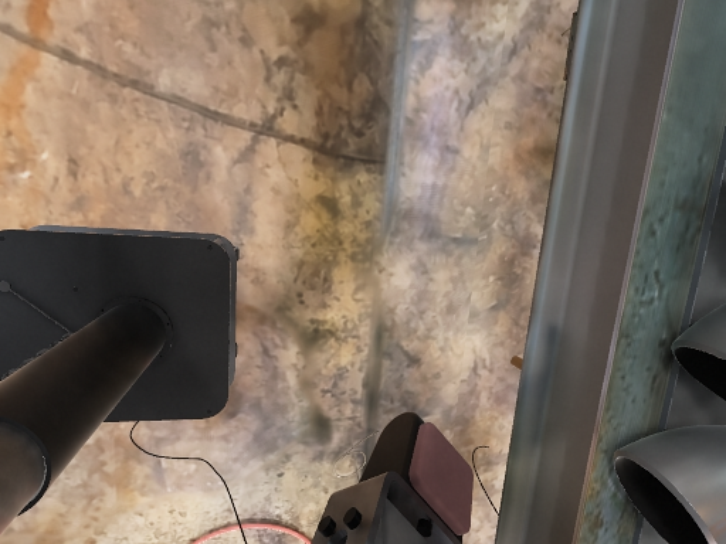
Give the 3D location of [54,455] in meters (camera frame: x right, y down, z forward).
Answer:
(-0.439, 0.262, 0.570)

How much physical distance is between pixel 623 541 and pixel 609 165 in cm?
45.3

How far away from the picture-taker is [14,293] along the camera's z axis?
101.3 centimetres

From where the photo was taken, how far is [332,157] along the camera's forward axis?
149.7cm

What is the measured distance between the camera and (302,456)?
1706 mm

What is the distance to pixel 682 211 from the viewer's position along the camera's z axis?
402 mm

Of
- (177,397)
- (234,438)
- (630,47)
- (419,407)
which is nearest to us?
(630,47)

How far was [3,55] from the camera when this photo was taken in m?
1.257

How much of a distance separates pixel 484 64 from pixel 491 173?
0.410 meters

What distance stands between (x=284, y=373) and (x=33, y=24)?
1.434 meters

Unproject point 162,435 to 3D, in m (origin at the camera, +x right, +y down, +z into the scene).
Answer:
(-0.792, 0.646, 1.579)

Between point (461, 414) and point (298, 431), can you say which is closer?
point (298, 431)

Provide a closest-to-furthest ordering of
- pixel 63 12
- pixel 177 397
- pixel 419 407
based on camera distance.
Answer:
pixel 177 397, pixel 63 12, pixel 419 407

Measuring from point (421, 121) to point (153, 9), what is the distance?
3.206 ft

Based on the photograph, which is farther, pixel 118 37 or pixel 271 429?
pixel 271 429

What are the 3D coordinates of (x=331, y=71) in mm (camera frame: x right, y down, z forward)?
(-115, -723, 1441)

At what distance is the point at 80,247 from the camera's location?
1.028 meters

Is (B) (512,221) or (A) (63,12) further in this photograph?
(B) (512,221)

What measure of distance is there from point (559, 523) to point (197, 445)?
1.457m

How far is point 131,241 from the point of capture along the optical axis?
1047 millimetres

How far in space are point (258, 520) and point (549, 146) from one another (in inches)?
78.85

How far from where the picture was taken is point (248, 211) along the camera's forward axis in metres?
1.479

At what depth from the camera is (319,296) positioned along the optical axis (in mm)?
1586
